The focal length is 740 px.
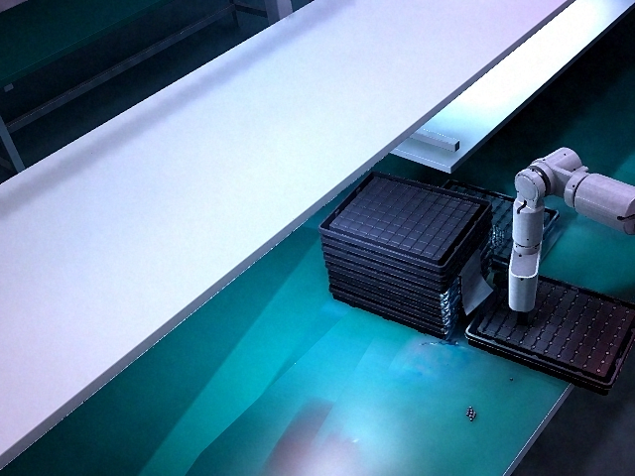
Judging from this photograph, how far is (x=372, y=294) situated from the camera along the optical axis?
60.84 inches

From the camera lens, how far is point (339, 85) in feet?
4.26

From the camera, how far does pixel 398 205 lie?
1.53m

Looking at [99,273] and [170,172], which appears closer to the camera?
[99,273]

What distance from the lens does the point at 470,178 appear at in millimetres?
1904

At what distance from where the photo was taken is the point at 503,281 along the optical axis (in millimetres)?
1394

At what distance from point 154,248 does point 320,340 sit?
0.61 meters

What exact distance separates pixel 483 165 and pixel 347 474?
37.81 inches

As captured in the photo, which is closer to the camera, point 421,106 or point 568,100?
point 421,106

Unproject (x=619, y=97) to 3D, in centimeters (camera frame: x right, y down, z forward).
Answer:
(85.2, -39.6, 210.1)

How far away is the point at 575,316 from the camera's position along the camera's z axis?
1457mm

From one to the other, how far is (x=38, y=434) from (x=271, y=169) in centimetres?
50.7

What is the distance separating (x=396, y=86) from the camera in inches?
50.00

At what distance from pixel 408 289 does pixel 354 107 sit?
40.2 centimetres

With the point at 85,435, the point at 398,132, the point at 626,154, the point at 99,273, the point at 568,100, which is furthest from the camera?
the point at 568,100

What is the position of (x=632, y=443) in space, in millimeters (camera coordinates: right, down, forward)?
(866, 566, 2047)

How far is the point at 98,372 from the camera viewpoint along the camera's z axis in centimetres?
85.6
